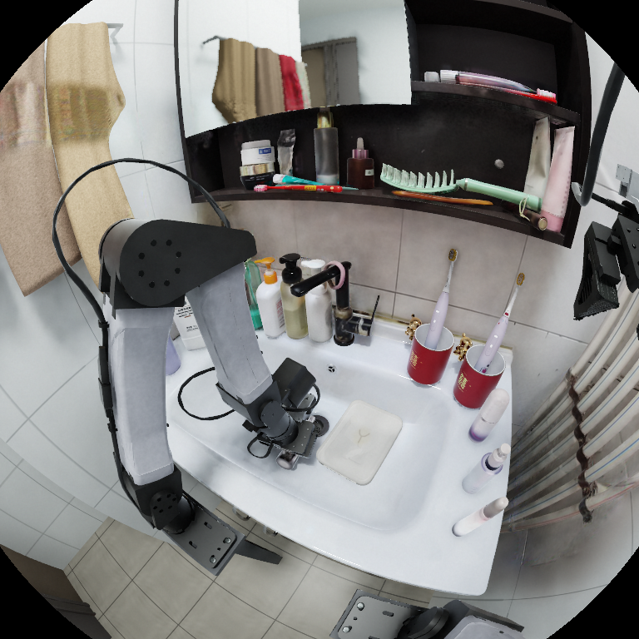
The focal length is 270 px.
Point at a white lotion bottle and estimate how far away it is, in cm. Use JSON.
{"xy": [267, 306], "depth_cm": 61.0}
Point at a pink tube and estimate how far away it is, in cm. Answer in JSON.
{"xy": [562, 159], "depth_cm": 20.7}
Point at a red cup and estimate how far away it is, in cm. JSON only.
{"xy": [426, 371], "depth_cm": 48.6}
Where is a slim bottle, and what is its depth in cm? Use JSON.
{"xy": [463, 527], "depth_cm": 24.6}
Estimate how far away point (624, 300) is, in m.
0.248
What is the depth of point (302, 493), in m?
0.439
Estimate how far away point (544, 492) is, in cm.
38.2
